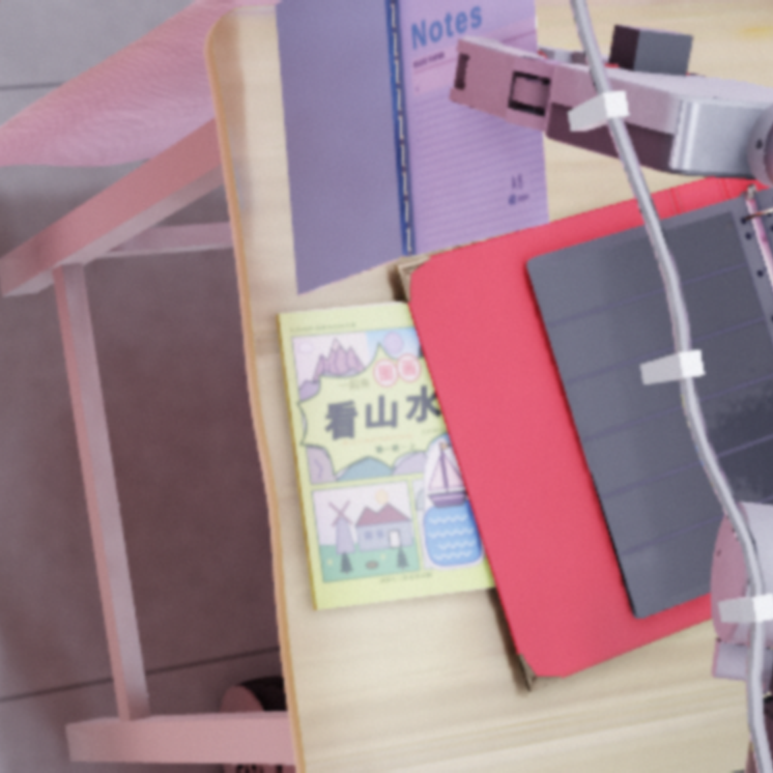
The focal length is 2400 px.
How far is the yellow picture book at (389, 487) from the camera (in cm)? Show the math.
Physical span ≈ 21.0 cm
Edge pixels: (366, 305), (404, 598)
Apparent span = √((404 - 366)² + (598 - 305)²) = 295 px
Depth = focal length × physical span / apparent span = 2400 × 21.0 / 295 = 170.8 cm
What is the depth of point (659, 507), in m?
1.785
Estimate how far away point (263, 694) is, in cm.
231.2
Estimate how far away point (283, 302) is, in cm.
169.2
